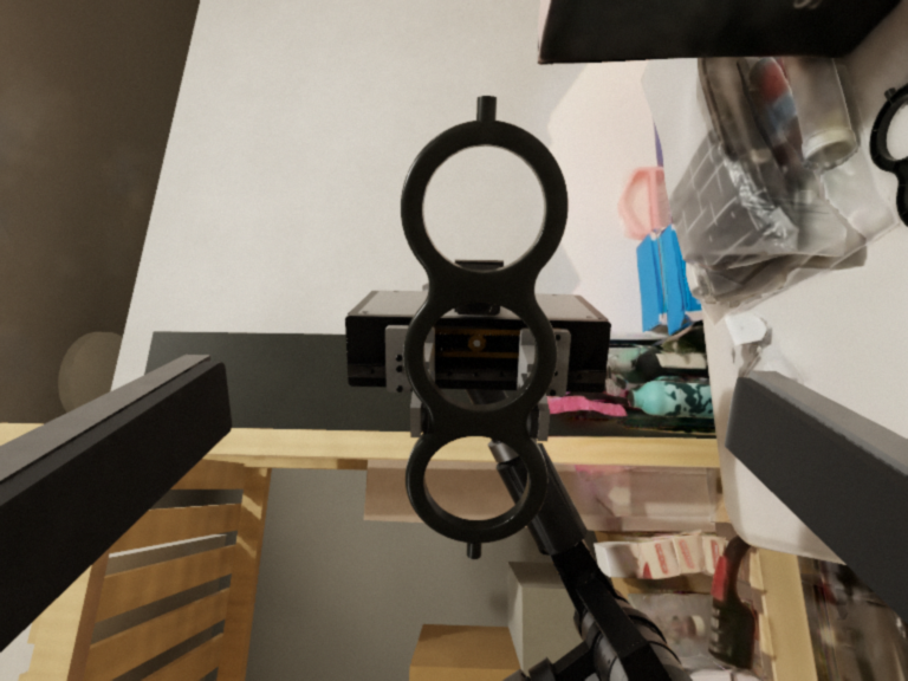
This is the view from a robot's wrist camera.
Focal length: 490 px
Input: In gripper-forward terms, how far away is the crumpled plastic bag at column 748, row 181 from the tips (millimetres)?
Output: Something like 377 mm.
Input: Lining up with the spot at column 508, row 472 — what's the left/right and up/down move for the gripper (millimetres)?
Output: 38 mm to the right and 221 mm down should do it.
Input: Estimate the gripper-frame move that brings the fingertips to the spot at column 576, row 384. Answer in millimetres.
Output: Using the gripper's own axes, the move from the fingertips to the spot at column 576, row 384 is 62 mm to the right, 73 mm down and 198 mm forward.
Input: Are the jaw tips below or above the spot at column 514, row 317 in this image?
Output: The jaw tips appear below the spot at column 514, row 317 in the image.
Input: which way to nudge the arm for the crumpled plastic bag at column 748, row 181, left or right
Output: From what I can see, right.
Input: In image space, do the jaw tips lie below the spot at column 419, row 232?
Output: Yes.
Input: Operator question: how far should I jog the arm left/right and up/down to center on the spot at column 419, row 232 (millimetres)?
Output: Needs 20 mm to the left and 21 mm up to point at the spot at column 419, row 232.
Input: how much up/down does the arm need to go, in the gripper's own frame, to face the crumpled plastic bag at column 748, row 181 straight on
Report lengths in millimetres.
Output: Move 47 mm up.
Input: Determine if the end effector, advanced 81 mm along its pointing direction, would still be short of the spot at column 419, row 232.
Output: Yes
